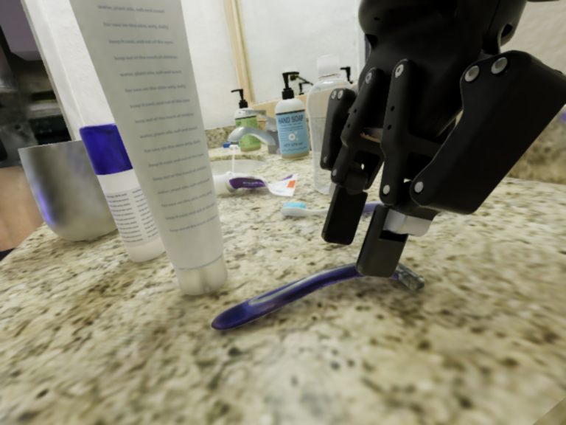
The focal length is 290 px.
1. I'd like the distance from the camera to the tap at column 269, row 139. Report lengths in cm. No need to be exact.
78
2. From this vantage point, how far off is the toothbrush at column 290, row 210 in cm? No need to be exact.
31
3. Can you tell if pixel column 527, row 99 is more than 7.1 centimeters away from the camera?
yes
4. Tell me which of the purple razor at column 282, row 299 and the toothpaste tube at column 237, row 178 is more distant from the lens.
toothpaste tube
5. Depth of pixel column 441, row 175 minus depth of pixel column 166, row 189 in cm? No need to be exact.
-6
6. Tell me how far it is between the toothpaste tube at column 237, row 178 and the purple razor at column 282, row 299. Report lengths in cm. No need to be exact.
28
